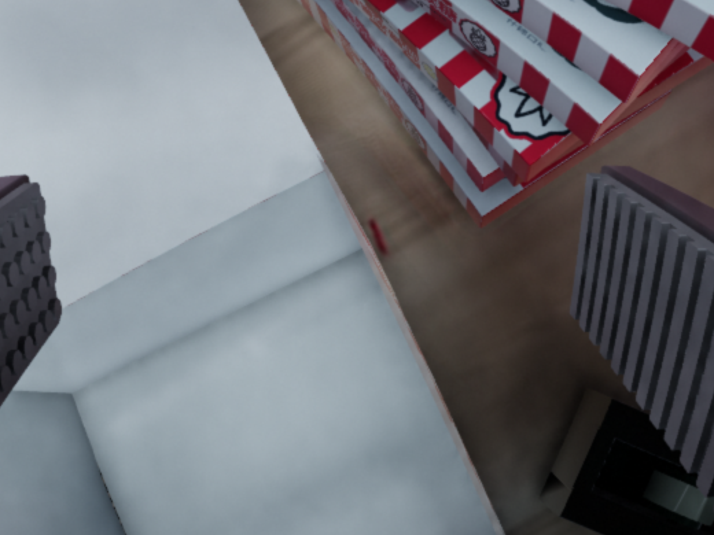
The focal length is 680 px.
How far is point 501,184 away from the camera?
334 millimetres

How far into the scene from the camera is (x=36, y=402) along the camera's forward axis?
0.352 meters

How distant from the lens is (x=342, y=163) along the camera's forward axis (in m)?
0.402

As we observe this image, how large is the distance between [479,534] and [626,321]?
11.94 inches

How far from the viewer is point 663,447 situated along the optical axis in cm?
27.9

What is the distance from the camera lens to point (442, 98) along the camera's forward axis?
32.1 centimetres

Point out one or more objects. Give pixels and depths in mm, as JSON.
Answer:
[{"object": "snack box", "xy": [490, 25], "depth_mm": 243}]

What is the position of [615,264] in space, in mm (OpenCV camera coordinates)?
(33, -1, 83)

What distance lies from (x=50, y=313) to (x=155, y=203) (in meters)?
0.162

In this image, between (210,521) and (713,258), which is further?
(210,521)

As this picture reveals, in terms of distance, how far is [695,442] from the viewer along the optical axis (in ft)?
0.204

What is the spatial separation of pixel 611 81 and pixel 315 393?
0.765 ft

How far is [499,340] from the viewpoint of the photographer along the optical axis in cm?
36.9

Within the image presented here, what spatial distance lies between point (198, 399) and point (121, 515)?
8.8cm

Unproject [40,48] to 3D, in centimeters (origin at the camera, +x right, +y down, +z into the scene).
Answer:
(-9.7, -6.9, 18.9)

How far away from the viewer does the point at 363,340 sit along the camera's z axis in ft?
1.239
